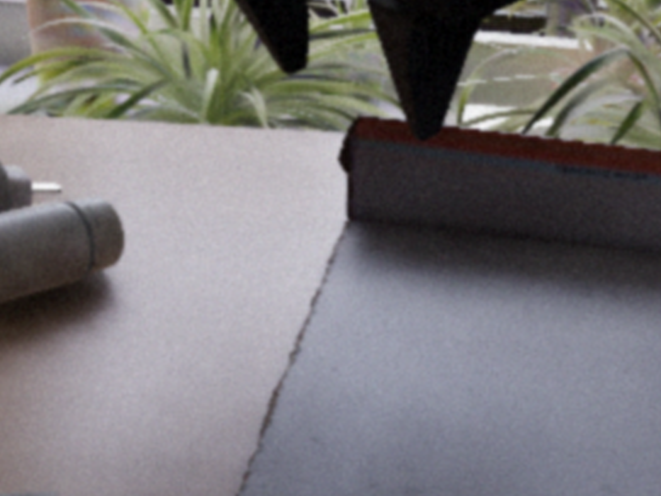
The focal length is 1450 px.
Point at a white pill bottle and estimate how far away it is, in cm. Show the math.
Pixel: (42, 258)
Edges: (13, 212), (33, 291)
Size in the image = sqrt((33 - 13)**2 + (291 - 212)**2) = 81 px
Real size ~ 3.1 cm
Depth = focal length * real size / size in the image = 1450 * 3.1 / 81 = 55.5 cm
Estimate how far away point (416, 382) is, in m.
0.521
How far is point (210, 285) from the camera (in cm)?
59.0
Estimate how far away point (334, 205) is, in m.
0.691
